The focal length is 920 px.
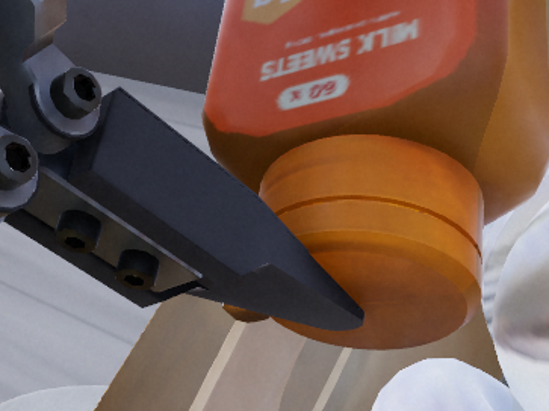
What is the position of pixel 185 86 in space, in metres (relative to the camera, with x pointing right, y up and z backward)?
(-0.155, 0.206, -1.594)

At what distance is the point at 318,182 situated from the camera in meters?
0.137

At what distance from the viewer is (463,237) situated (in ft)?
0.448

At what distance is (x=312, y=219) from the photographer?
133mm

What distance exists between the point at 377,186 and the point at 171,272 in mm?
34

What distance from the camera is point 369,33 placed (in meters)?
0.147

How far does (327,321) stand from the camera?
14.5 centimetres

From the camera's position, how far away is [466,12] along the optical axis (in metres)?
0.141

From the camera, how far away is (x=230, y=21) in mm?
167

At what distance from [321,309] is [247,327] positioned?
7.3 cm

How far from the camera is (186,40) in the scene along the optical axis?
1.446 metres

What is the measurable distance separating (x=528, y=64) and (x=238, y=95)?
0.047m

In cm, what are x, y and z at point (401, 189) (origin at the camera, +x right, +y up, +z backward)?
(1.8, 0.2, -13.4)

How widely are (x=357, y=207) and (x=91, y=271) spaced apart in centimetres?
3.9

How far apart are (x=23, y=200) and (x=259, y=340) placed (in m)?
0.128

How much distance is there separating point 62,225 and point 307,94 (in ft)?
0.174

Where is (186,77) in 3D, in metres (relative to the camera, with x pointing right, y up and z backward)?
(-0.149, 0.217, -1.560)

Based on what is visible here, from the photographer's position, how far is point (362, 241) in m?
0.130
